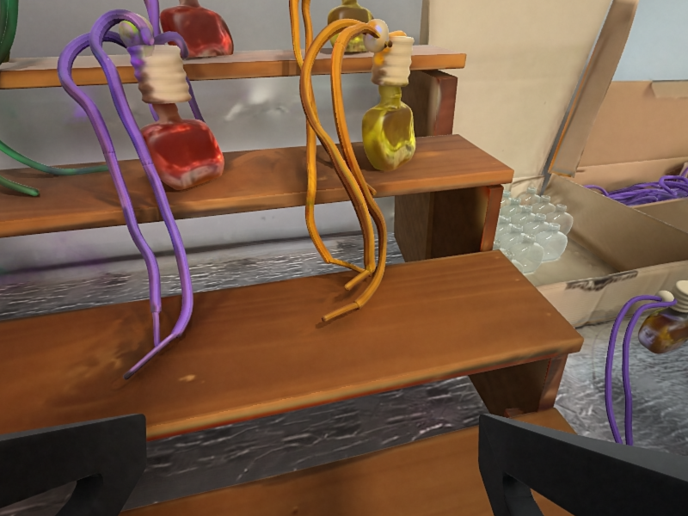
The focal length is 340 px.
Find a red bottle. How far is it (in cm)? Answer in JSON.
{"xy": [169, 138], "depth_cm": 16.2}
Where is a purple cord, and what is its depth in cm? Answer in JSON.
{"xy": [152, 11], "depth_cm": 17.0}
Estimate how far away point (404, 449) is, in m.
0.17
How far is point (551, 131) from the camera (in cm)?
43.0
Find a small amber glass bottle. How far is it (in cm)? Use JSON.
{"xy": [660, 337], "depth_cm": 27.5}
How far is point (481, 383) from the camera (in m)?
0.24
